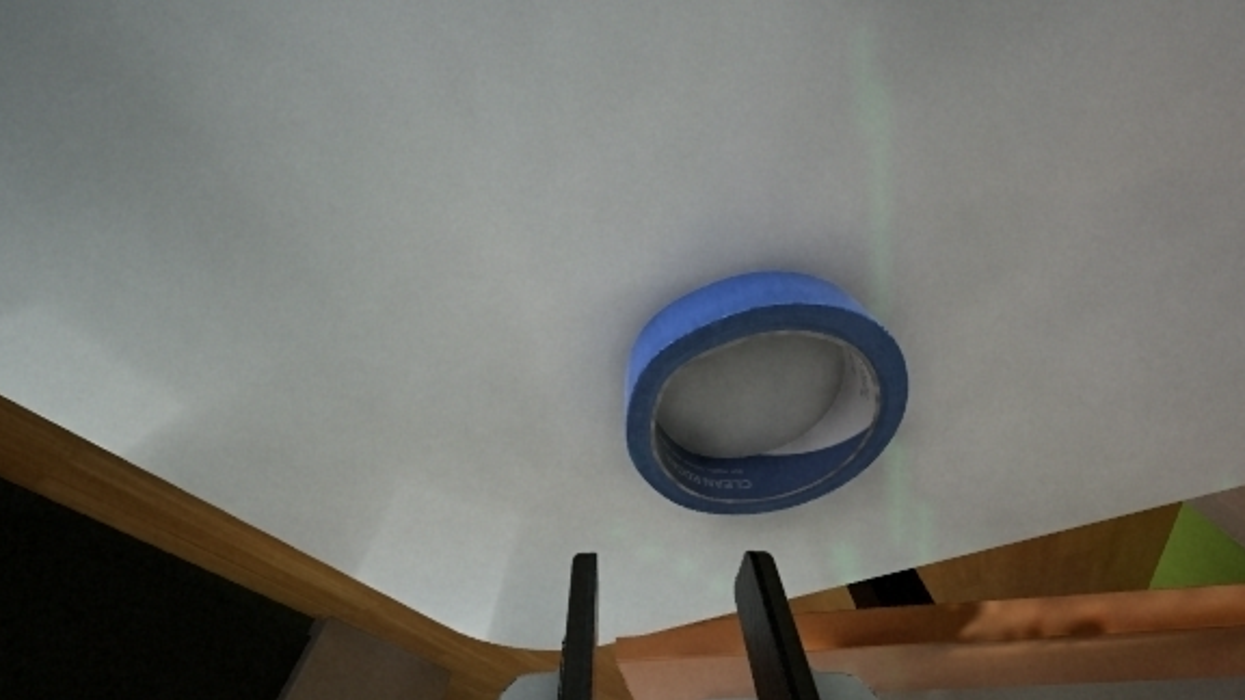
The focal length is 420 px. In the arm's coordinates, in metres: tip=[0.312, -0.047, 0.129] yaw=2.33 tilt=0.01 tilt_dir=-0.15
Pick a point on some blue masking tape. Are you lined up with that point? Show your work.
Blue masking tape: pixel (824, 467)
Spot straight below the gripper: (652, 405)
Offset right in the image ≈ 0.067 m
Offset up in the image ≈ -0.014 m
Image right, in the arm's axes = (cos(yaw), sin(yaw)) = (cos(2.33), sin(2.33)) = (-0.688, 0.725)
Image up, in the arm's axes = (-sin(yaw), cos(yaw)) = (-0.725, -0.688)
Move = offset right × image right + offset up × image up = 0.067 × (-0.688, 0.725) + (-0.014) × (-0.725, -0.688) = (-0.036, 0.058) m
Target = tip + move = (0.312, -0.047) + (-0.036, 0.058) = (0.276, 0.011) m
Length of the move = √((-0.036)² + 0.058²) = 0.068 m
Lined up (within 0.02 m)? 0.068 ≥ 0.02, so no
